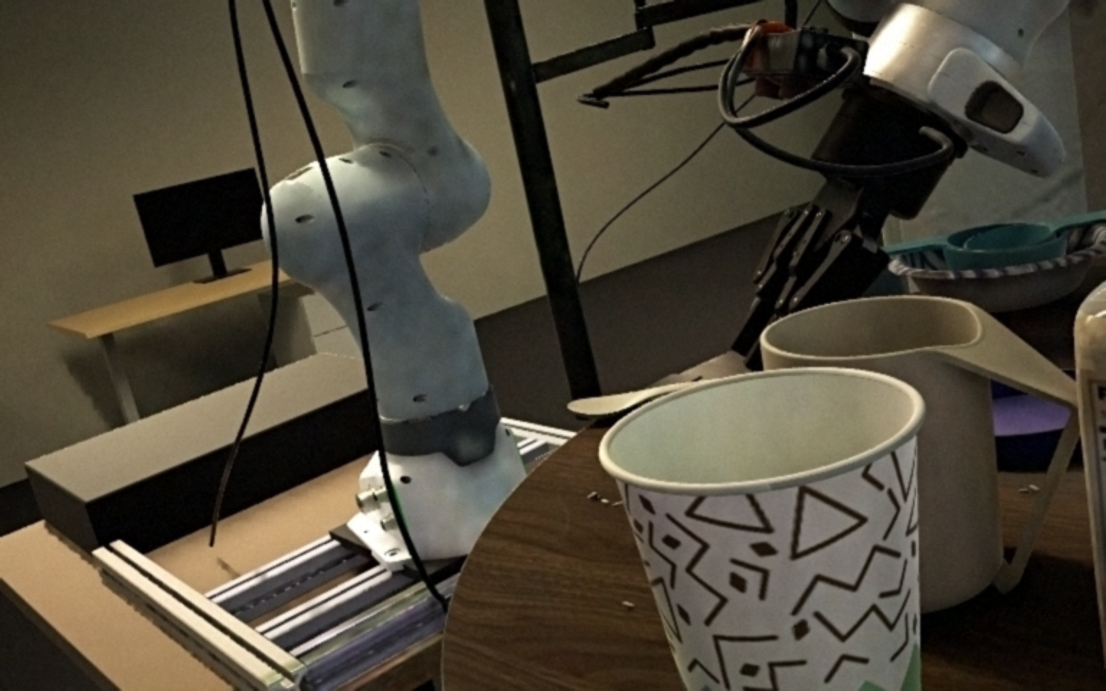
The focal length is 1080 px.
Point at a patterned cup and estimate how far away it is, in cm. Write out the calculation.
Location: (736, 511)
Endpoints: (632, 529), (918, 529)
Apparent span = 918 − 632 = 286 px
Real span ≈ 7.3 cm
Depth = focal length × real span ÷ apparent span = 1080 × 7.3 ÷ 286 = 27.6 cm
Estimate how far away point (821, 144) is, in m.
0.651
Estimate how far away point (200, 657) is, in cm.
102.0
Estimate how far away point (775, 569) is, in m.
0.263
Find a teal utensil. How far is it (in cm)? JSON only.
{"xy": [1034, 232], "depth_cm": 77.1}
